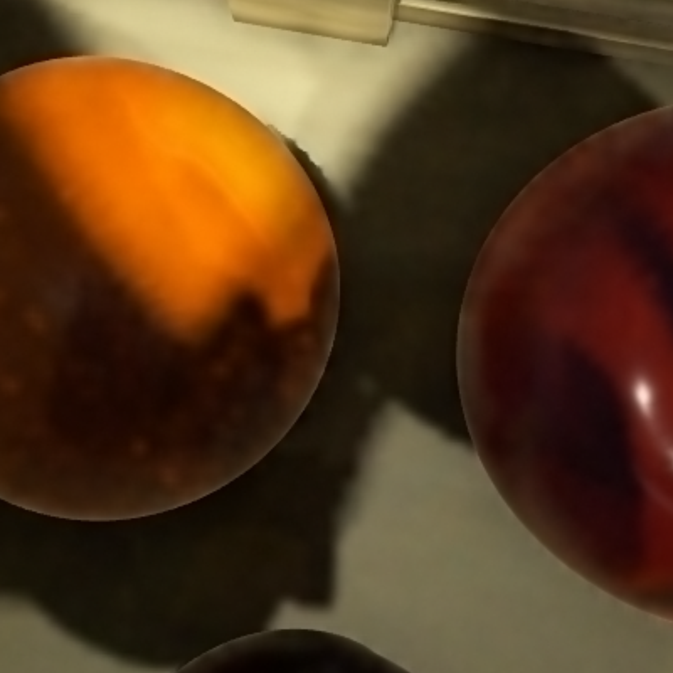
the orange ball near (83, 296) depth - 11.9 centimeters.
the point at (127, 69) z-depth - 13.6 centimeters.
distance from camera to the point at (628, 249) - 12.1 centimeters.
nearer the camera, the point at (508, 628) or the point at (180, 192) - The point at (180, 192).
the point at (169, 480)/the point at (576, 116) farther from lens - The point at (576, 116).
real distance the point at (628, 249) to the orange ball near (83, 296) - 6.7 centimeters.
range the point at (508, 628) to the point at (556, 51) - 11.1 centimeters.
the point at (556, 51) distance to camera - 19.3 centimeters.
